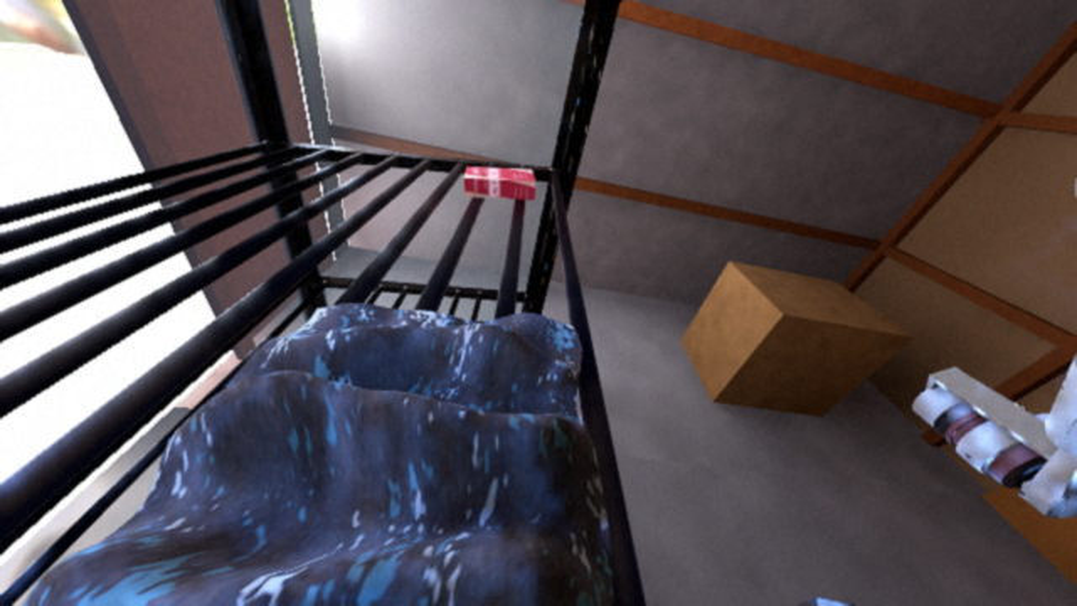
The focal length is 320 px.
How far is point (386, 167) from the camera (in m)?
0.47
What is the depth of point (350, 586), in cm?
7.1
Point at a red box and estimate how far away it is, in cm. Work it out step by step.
Location: (478, 187)
Edge pixels: (464, 181), (535, 184)
Size in pixels = sqrt((535 - 464)^2 + (184 - 181)^2) = 71 px
Physical size: about 8.1 cm
Distance = focal length * physical size / size in pixels = 320 * 8.1 / 71 = 36.5 cm
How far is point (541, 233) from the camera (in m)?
0.60
